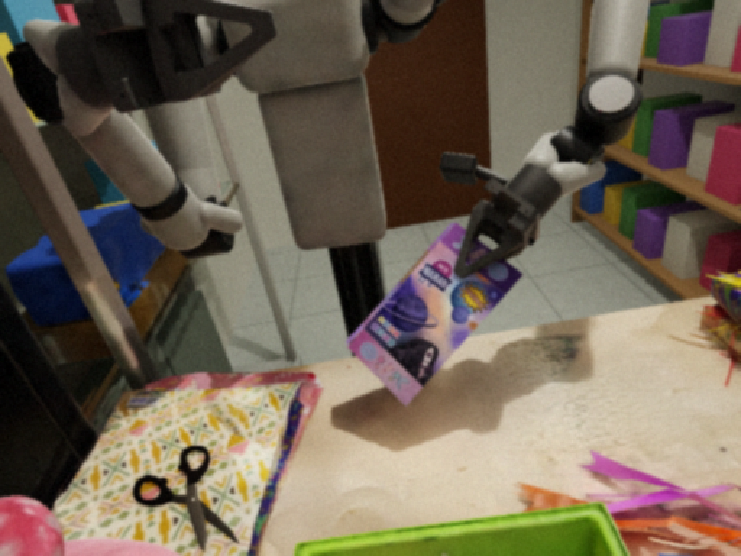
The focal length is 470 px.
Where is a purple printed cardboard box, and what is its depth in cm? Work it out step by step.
Pixel: (429, 313)
Edge pixels: (399, 282), (464, 340)
Span in pixels = sqrt((464 - 399)**2 + (340 - 282)**2) = 87 px
Actual span ~ 10.3 cm
Distance = focal length * actual span / span in pixels = 470 * 10.3 / 87 = 55.6 cm
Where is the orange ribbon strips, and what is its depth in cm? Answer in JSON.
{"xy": [721, 536], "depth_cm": 39.7}
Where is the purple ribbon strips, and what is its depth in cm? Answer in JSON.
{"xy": [670, 495], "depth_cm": 43.6}
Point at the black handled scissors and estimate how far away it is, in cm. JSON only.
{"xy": [190, 500], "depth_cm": 52.5}
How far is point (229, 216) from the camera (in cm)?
65.2
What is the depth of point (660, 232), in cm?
203.4
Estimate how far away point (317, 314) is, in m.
2.328
